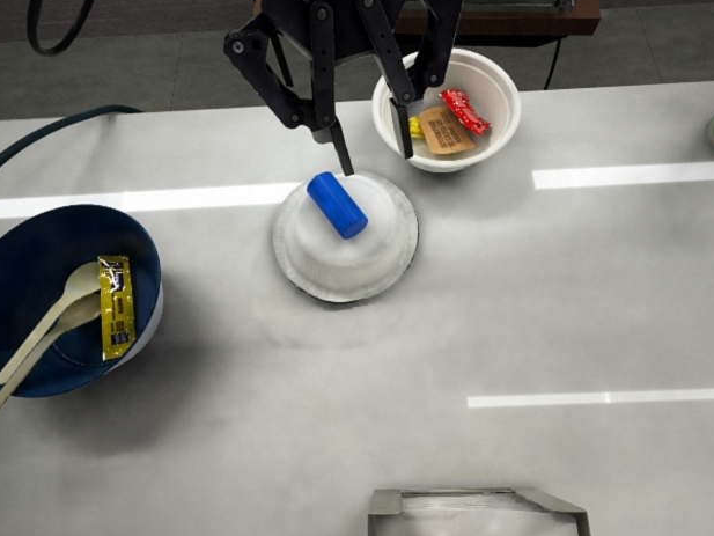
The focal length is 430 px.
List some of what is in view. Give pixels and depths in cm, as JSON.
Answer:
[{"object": "yellow sachet", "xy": [123, 323], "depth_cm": 42.8}, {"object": "blue cylinder", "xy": [326, 198], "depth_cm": 39.1}, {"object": "napkin holder", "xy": [385, 498], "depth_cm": 31.8}, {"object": "sugar sachet", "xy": [442, 131], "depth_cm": 47.0}]

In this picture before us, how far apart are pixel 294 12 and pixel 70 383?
348 mm

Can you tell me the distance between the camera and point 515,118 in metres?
0.425

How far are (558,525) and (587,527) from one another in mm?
18

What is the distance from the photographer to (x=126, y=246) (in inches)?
17.47

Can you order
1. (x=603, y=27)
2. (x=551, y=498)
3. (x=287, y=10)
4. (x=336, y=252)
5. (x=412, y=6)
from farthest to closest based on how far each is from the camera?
(x=603, y=27)
(x=412, y=6)
(x=336, y=252)
(x=551, y=498)
(x=287, y=10)

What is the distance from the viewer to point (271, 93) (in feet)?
0.819

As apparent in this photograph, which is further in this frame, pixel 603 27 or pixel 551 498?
pixel 603 27

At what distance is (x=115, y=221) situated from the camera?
421 millimetres

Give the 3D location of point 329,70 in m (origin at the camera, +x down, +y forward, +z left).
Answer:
(-0.112, 0.243, 0.015)

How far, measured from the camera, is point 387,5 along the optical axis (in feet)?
0.764

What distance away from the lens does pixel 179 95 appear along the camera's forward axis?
1.665m

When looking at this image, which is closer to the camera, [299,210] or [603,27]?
[299,210]

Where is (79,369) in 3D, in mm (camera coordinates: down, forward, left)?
(97, 419, 263)

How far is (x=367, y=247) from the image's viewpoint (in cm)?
40.6

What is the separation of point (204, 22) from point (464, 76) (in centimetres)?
172.0

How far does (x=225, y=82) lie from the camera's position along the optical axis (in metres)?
1.671

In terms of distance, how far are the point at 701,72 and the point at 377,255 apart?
1.836 meters
